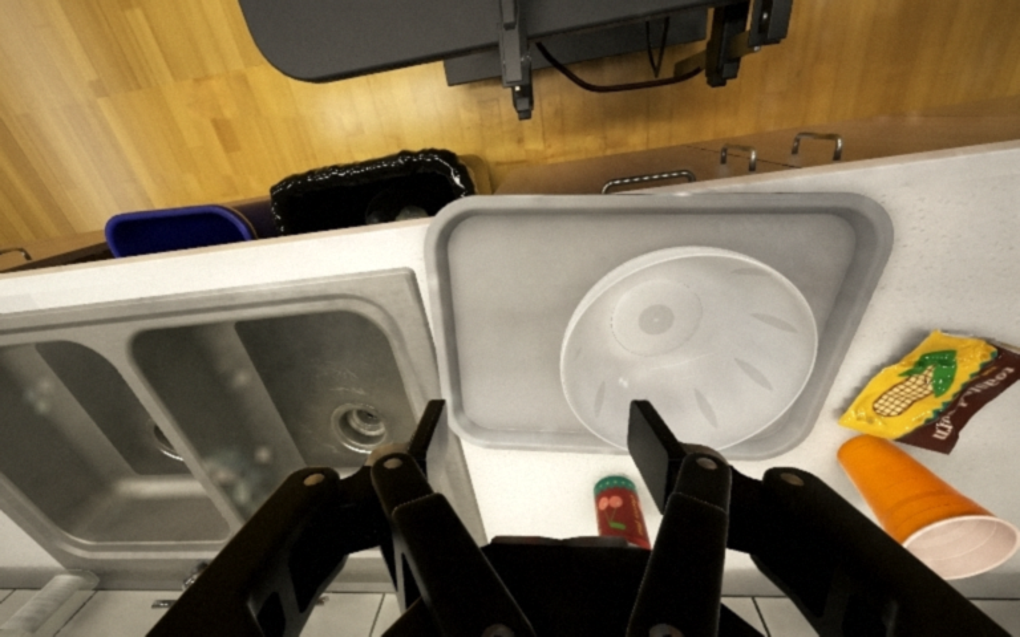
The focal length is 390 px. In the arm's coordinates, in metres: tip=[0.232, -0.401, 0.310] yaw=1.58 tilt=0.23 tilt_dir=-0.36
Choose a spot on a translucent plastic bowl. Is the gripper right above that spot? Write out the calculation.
Translucent plastic bowl: pixel (651, 333)
Going straight down, the gripper lands at: (542, 244)
Error right in the picture ≈ 0.116 m
Error up in the picture ≈ -0.091 m
Picture right, in the arm's axes = (cos(yaw), sin(yaw)) = (cos(1.58), sin(1.58)) = (-0.009, 1.000)
Picture up, in the arm's axes = (-sin(yaw), cos(yaw)) = (-1.000, -0.009)
Move = error right · picture right + error up · picture up = 0.116 · (-0.009, 1.000) + (-0.091) · (-1.000, -0.009) = (0.090, 0.117) m
New position = tip + move = (0.232, -0.401) + (0.090, 0.117) = (0.322, -0.284) m
Distance to move = √(0.090² + 0.117²) = 0.148 m
Lined up (within 0.02 m)? 0.148 ≥ 0.02, so no
